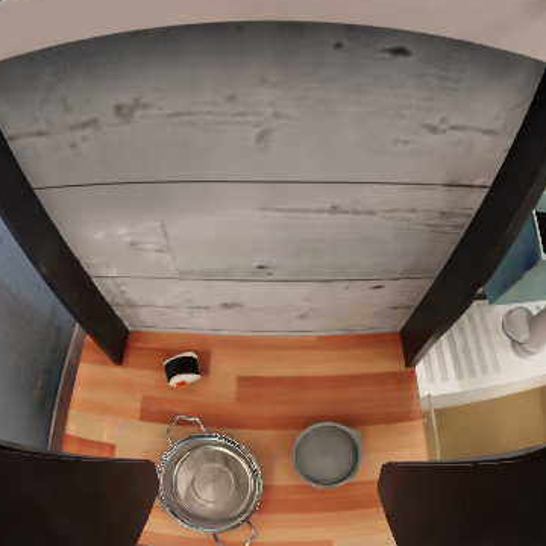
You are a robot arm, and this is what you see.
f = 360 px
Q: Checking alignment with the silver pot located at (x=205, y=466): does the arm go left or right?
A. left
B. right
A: A
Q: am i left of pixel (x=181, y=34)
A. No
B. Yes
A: A
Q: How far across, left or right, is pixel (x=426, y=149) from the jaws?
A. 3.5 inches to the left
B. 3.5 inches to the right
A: B
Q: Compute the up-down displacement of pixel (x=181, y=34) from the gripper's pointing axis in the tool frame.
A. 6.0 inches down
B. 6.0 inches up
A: B
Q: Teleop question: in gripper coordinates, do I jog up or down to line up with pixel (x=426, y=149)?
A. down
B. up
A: B
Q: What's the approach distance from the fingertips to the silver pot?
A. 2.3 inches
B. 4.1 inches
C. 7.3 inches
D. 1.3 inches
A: C
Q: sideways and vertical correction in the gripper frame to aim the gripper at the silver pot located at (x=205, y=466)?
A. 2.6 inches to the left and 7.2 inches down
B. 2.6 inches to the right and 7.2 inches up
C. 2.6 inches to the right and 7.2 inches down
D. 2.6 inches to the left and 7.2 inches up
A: A
